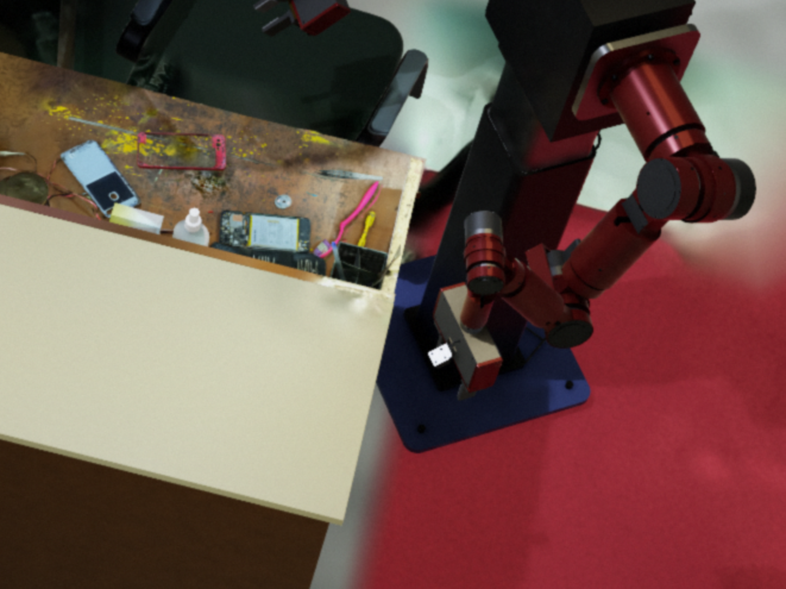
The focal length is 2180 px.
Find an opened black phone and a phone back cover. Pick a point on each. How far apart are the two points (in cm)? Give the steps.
Opened black phone: pixel (271, 237), depth ≈ 376.6 cm
Phone back cover: pixel (109, 182), depth ≈ 378.2 cm
Gap across the image ≈ 29.6 cm
Depth gap = 378.2 − 376.6 = 1.6 cm
Straight-line distance = √(gap across the image² + depth gap²) = √(29.6² + 1.6²) = 29.6 cm
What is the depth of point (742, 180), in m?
3.386
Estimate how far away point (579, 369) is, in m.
4.545
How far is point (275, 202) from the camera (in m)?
3.810
